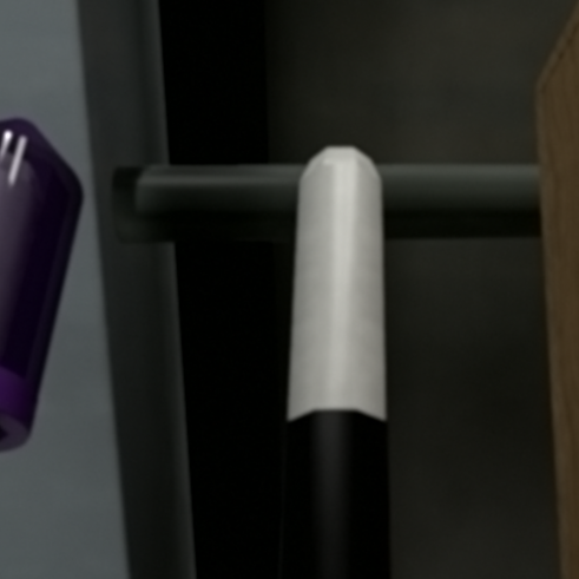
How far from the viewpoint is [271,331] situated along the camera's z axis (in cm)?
54.6

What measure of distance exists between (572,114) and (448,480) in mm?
440

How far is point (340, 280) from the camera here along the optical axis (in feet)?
0.388

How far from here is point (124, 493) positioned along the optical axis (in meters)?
0.389

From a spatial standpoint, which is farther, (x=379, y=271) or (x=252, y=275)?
(x=252, y=275)

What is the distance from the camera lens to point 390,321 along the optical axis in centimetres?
53.5

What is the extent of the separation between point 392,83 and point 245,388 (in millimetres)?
247

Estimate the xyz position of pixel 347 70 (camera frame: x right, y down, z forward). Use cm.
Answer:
(4.2, -15.1, 51.1)

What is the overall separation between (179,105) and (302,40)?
0.444ft

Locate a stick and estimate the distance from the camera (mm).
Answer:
[334,423], 104 mm

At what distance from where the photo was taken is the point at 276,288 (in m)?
0.540

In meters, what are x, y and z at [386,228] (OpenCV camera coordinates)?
(0.055, -0.033, 0.403)

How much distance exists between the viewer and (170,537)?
0.531 metres

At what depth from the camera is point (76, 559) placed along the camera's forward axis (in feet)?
1.272

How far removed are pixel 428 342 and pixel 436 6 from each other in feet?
0.774

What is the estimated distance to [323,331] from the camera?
0.113 m
